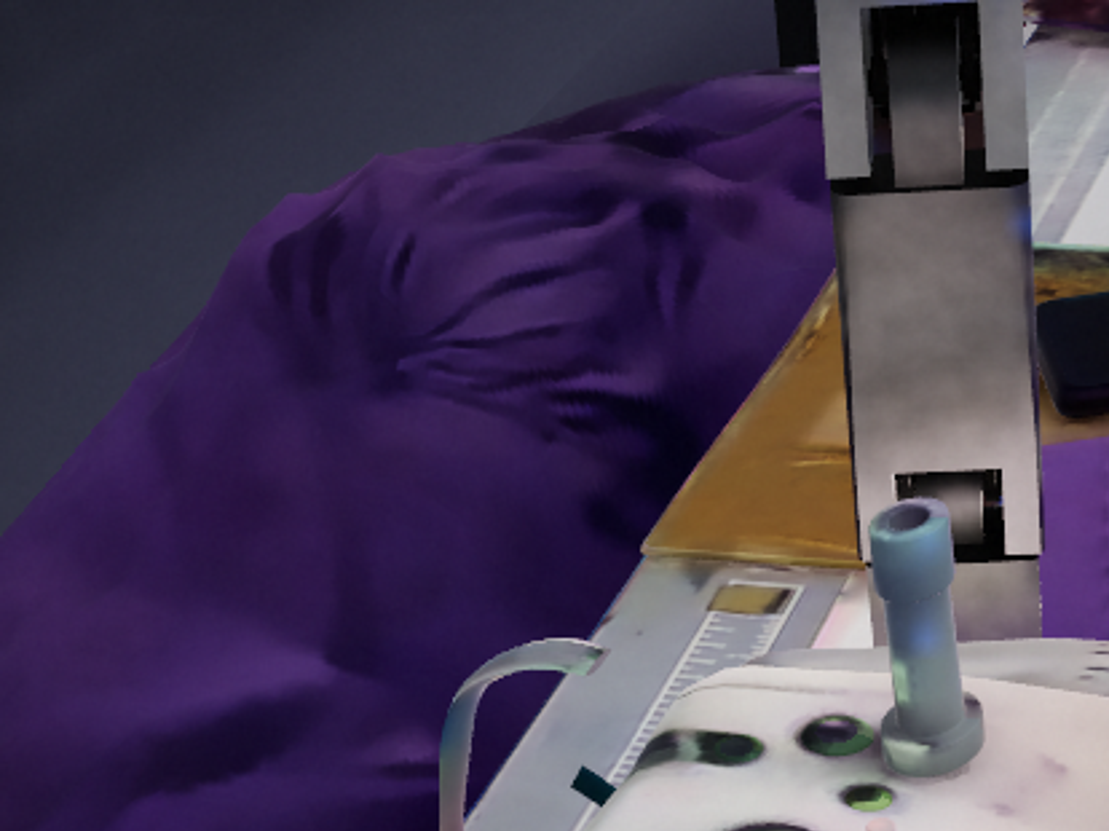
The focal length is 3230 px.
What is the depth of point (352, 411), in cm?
139.7
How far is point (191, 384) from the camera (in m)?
1.455
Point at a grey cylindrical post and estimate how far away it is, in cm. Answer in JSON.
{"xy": [922, 609], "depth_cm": 47.9}
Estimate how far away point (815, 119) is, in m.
1.603
